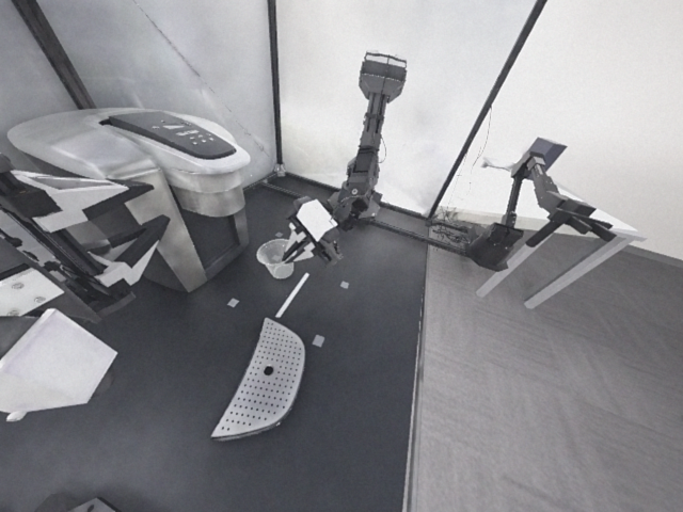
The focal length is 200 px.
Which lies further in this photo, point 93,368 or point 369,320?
point 369,320

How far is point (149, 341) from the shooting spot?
0.378m

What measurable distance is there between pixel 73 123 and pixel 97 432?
44.1 cm

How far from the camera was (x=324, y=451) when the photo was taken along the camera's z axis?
1.006 ft

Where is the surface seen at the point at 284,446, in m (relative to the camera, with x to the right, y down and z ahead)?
(-0.087, 0.292, 0.304)

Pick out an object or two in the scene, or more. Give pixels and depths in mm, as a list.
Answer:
- perforated drip tray [245,412]: 302 mm

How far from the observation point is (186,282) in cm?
44.1

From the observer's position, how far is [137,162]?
0.280m

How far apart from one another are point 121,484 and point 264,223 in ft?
1.960

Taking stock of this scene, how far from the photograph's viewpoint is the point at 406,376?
0.403 metres

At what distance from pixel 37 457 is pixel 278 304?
1.182 ft

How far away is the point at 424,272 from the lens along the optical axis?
633mm

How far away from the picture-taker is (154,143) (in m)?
0.286

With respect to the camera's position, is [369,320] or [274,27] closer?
[369,320]

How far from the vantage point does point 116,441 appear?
0.928 ft

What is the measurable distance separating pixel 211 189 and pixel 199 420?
14.43 inches

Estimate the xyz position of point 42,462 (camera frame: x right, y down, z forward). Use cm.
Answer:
(-39.2, 27.0, 26.0)

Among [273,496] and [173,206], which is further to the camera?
[173,206]
